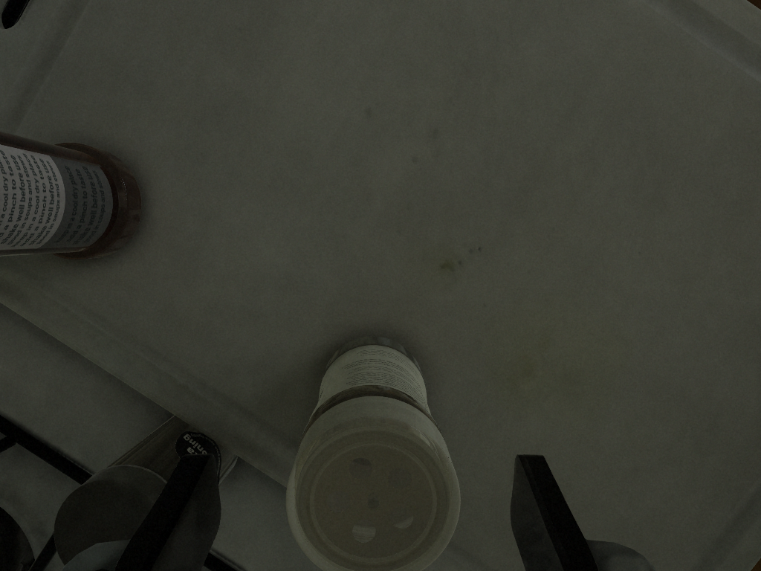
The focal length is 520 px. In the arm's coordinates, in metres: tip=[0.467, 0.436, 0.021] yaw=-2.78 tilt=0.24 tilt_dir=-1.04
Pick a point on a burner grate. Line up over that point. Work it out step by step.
Burner grate: pixel (72, 471)
Going straight down, the gripper lands at: (375, 396)
Offset right in the image ≈ -0.171 m
Offset up in the image ≈ -0.068 m
Image right, in the arm's axes = (cos(yaw), sin(yaw)) = (cos(-2.78), sin(-2.78)) = (-0.935, -0.354)
Image up, in the arm's axes = (-sin(yaw), cos(yaw)) = (0.354, -0.935)
Move = offset right × image right + offset up × image up = -0.171 × (-0.935, -0.354) + (-0.068) × (0.354, -0.935) = (0.136, 0.124) m
New position = tip + move = (0.467, 0.436) + (0.136, 0.124) = (0.603, 0.560) m
Distance to move = √(0.136² + 0.124²) = 0.184 m
Lined up to begin with (within 0.02 m)? 0.184 ≥ 0.02, so no
